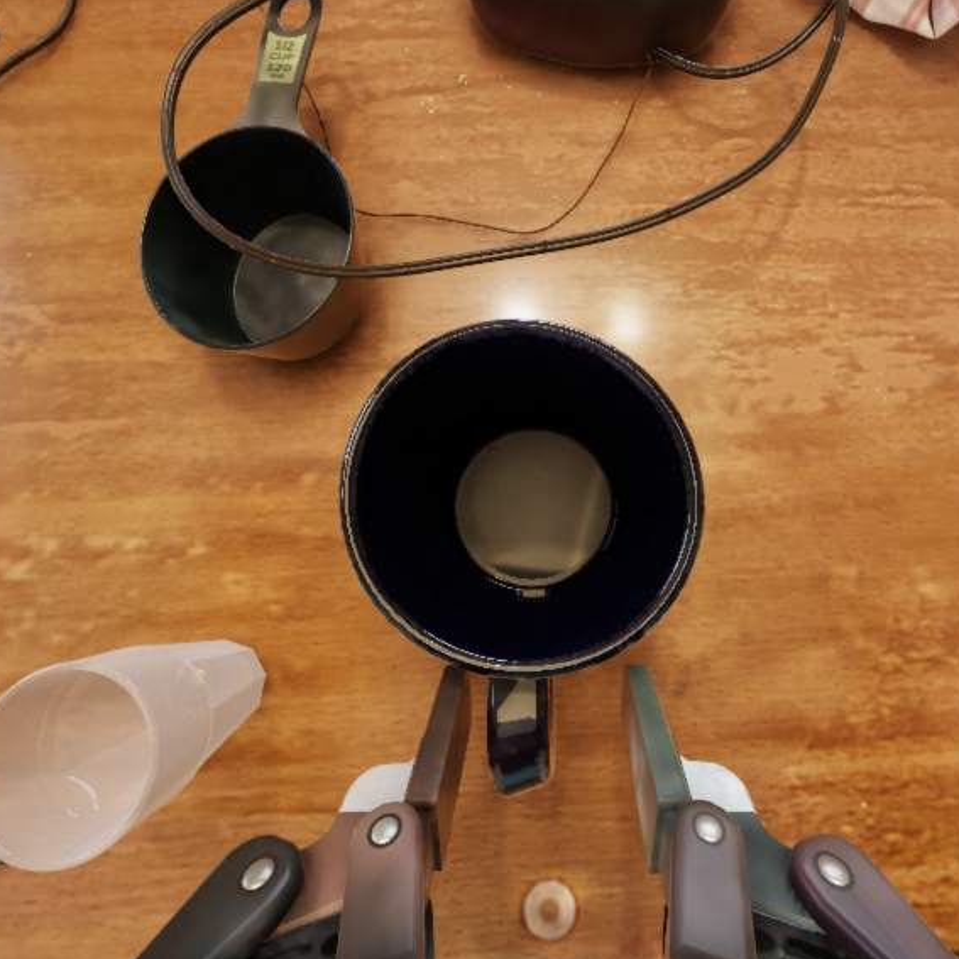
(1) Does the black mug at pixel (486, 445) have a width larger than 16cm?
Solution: no
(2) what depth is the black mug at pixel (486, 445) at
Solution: The depth is 19.6cm.
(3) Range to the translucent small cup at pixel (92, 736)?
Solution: Roughly 15.0cm.
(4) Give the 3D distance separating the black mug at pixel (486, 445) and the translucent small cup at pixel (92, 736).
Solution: Approximately 16.2cm.
